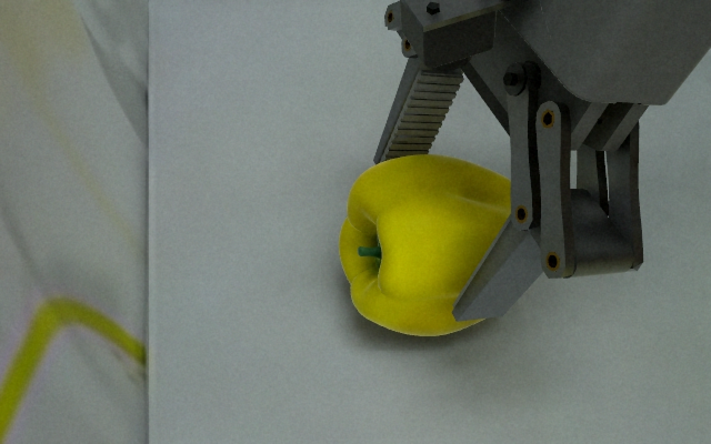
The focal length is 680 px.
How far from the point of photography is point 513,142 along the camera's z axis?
0.729 feet

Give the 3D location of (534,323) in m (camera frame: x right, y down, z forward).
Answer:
(0.086, 0.049, 0.326)

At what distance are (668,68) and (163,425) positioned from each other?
9.23 inches

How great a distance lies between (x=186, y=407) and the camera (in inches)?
11.56

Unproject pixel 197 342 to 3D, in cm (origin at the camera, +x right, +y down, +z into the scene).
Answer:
(-7.3, 5.6, 31.4)

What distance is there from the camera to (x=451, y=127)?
41.2 centimetres

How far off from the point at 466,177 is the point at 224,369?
13.8 centimetres

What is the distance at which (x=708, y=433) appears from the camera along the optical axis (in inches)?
11.56

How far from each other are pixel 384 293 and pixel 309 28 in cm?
25.7

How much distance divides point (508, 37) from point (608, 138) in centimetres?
4.8

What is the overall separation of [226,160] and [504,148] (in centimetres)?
16.3

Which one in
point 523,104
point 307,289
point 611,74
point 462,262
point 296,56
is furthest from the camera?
point 296,56

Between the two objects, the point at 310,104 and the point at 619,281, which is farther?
the point at 310,104

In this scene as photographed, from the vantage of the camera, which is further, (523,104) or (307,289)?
(307,289)

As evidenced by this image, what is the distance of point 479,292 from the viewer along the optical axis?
0.250m

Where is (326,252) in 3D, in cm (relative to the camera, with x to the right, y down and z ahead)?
(-1.5, 1.6, 34.9)

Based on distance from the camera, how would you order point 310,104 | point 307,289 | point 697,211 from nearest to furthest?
point 307,289 < point 697,211 < point 310,104

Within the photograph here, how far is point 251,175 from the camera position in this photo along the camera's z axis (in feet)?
1.251

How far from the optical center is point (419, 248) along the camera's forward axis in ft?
0.876

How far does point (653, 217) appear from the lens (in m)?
0.371

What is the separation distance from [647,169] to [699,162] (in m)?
0.033

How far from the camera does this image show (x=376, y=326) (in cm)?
32.2

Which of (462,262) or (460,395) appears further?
(460,395)
